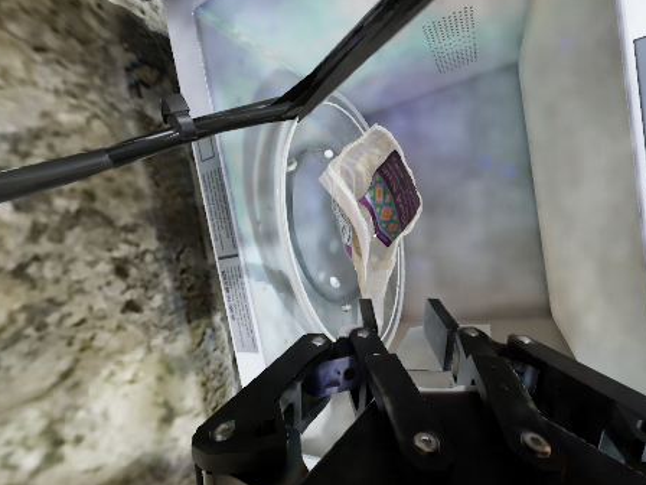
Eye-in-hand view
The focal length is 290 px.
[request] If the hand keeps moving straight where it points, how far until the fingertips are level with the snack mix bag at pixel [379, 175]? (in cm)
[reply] around 13.2 cm
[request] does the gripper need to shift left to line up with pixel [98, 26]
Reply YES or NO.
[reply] YES
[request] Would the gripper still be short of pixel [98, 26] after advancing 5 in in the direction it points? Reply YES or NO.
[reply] NO
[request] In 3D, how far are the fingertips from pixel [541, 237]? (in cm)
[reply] around 29.5 cm
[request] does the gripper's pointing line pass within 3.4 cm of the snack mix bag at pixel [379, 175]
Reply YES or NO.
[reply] NO
